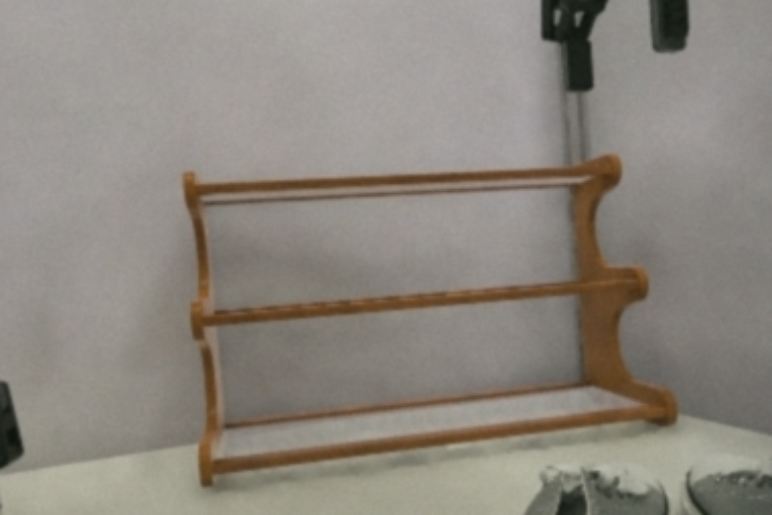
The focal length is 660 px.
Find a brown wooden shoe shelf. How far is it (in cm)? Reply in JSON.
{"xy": [268, 449], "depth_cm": 66.7}
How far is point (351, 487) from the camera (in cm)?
59.1
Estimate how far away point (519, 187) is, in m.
0.836
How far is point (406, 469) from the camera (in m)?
0.633
